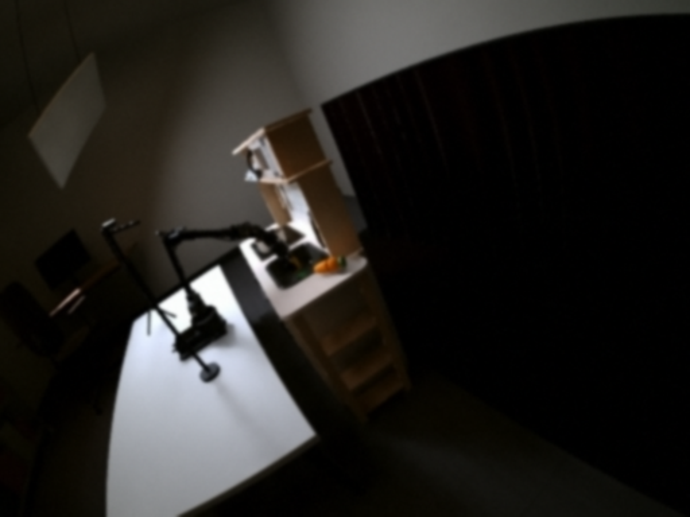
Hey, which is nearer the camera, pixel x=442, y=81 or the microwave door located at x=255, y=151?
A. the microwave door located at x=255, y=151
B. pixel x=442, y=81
A. the microwave door located at x=255, y=151
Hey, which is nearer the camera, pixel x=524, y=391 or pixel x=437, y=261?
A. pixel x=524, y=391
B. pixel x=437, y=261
A. pixel x=524, y=391
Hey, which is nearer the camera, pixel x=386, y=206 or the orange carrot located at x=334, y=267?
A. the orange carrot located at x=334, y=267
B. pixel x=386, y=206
A. the orange carrot located at x=334, y=267
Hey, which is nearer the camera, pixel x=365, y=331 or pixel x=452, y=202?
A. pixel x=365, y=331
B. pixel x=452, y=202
A. pixel x=365, y=331
